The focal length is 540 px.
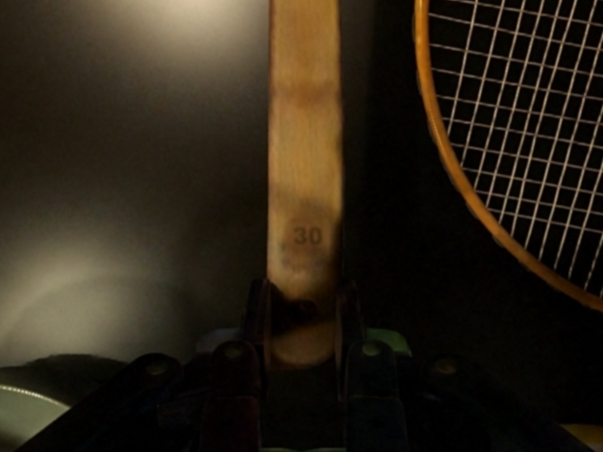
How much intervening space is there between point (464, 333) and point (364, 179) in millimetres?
97

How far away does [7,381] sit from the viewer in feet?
0.791

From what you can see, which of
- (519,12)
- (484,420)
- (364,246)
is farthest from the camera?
(364,246)

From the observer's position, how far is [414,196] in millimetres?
263

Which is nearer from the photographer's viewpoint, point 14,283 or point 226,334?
point 226,334

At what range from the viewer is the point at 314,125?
0.531 feet

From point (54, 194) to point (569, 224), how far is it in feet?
0.846

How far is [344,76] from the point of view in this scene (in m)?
0.253

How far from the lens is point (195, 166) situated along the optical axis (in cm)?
27.0

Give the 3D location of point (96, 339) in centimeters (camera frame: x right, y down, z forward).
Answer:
(-11.5, 6.4, 30.0)

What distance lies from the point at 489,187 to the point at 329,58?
0.134 m

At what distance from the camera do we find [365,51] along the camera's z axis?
0.249 m

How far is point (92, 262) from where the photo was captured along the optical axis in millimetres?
288

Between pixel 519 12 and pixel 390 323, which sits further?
pixel 390 323

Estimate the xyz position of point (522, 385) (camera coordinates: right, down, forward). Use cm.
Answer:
(11.8, 8.5, 28.3)

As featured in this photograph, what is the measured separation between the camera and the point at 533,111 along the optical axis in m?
0.248

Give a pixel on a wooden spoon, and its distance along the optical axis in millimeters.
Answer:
[313,62], 158 millimeters

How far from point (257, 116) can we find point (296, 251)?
10.9cm
